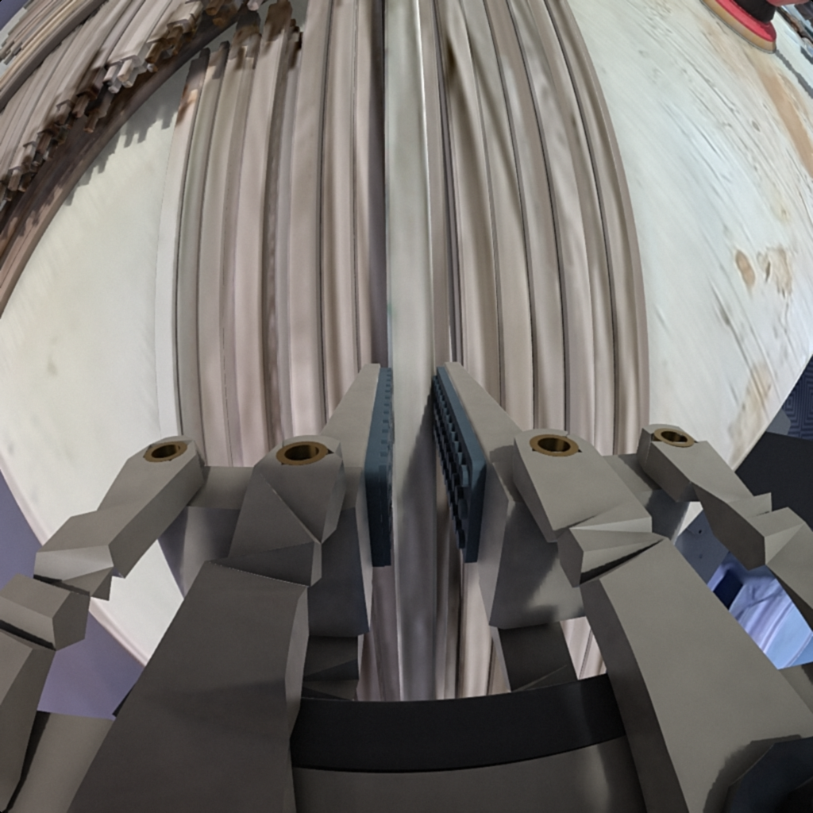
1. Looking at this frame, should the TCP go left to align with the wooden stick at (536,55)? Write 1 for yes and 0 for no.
0
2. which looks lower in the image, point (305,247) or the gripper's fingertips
the gripper's fingertips
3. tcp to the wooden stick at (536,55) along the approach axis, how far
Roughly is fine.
7 cm
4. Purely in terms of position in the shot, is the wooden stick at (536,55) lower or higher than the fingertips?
higher
